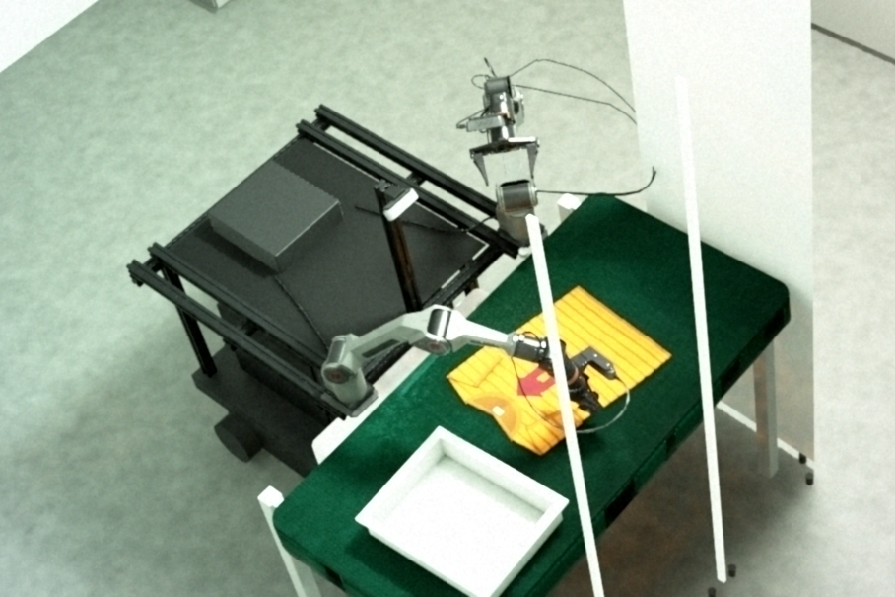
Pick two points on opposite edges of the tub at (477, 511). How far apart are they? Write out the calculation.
True span ≈ 36.3 cm
Edge pixels: (397, 472), (531, 556)
Span in pixels = √((531 − 397)² + (556 − 472)²) = 158 px
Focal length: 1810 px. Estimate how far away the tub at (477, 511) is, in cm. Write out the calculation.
Depth = focal length × true span / span in pixels = 1810 × 36.3 / 158 = 415.8 cm
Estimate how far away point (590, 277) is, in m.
4.442
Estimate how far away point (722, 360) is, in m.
4.219
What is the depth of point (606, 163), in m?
5.734
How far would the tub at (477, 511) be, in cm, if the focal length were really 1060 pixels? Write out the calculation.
Depth = focal length × true span / span in pixels = 1060 × 36.3 / 158 = 243.5 cm
